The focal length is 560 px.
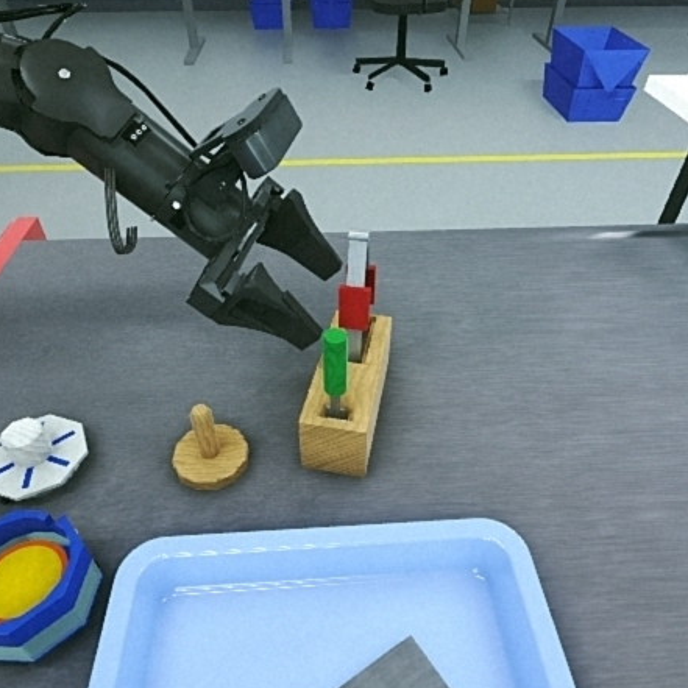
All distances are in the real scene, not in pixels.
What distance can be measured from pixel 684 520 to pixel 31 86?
0.536m

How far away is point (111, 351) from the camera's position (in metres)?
0.549

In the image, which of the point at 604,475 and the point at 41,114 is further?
the point at 604,475

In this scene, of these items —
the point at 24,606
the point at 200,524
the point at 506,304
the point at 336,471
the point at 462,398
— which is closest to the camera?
the point at 24,606

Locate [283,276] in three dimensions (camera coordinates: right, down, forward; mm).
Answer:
(-71, -78, 647)

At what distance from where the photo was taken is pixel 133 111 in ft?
1.222

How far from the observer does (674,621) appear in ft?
1.175

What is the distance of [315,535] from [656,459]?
290 millimetres

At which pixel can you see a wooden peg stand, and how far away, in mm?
[209, 456], 435 mm

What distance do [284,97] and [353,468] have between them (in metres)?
0.277

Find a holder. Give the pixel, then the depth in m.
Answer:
(362,407), 0.421 m

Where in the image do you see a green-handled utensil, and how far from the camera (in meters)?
(336, 347), 0.366 meters

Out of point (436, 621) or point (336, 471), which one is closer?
point (436, 621)

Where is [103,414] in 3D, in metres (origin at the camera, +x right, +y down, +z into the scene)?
(-0.212, 0.062, 0.488)

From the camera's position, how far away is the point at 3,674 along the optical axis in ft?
1.088

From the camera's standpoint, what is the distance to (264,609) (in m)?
0.360

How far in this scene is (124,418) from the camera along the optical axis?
484mm

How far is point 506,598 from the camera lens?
35.2 cm

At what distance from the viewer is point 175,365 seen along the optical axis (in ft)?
1.753

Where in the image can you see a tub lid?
[33, 456]

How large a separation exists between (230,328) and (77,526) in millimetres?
241
